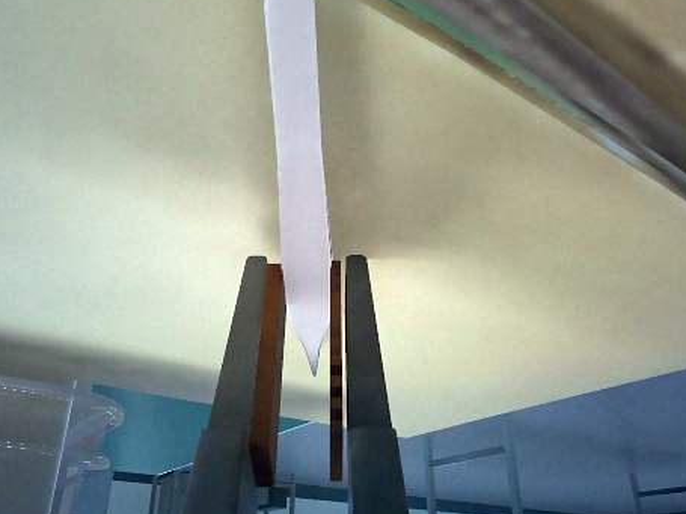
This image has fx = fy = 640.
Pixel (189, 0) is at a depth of 0.08 m.
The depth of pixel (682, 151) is 0.12 m.
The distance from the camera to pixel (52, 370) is 0.20 m.
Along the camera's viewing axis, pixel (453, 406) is 0.25 m out.
